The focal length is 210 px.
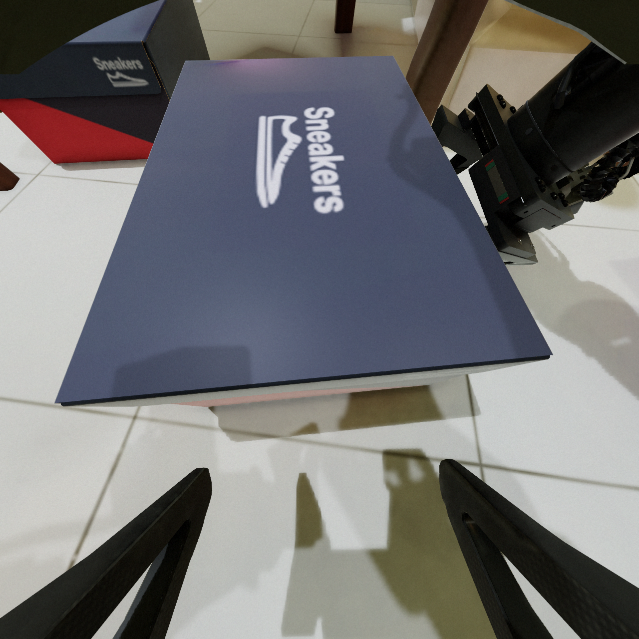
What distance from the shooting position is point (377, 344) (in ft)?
0.309

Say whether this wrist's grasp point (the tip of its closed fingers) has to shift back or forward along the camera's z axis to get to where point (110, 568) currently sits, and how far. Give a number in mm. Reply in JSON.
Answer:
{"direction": "back", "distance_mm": 39}

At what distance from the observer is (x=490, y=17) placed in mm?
262

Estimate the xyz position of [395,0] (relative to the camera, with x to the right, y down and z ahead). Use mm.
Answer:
(240, -1011, 656)

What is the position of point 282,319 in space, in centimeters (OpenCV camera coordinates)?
(-1.8, 0.0, 9.9)

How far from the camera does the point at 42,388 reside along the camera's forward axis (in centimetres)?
19.4

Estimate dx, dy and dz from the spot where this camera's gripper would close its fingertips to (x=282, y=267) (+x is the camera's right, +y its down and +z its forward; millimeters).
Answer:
(-22, -91, 26)

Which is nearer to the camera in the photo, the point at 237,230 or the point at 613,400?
the point at 237,230

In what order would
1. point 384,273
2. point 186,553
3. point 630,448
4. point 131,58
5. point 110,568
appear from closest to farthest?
point 110,568
point 186,553
point 384,273
point 630,448
point 131,58

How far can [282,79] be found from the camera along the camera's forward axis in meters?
0.194

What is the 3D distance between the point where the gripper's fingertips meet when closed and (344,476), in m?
0.110

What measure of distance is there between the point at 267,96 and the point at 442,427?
1.083ft

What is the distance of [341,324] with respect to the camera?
0.321 feet

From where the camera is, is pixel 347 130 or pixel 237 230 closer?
pixel 237 230

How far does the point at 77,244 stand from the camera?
26.1 cm

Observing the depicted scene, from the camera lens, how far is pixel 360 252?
115 mm

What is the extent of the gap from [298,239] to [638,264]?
0.433 meters

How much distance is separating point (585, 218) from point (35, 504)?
668 mm

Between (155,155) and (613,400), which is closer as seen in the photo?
(155,155)

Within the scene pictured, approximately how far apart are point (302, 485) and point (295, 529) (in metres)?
0.027

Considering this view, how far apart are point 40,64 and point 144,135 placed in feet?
0.302

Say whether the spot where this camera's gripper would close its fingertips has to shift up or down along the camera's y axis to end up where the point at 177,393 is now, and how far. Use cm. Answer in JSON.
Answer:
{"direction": "up", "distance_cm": 3.2}

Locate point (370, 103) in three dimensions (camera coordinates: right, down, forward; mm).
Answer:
(44, -186, 178)

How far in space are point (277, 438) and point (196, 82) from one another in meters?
0.330

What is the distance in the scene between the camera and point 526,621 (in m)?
0.055

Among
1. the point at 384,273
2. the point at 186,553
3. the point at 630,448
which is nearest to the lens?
the point at 186,553

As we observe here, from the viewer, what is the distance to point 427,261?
0.113 metres
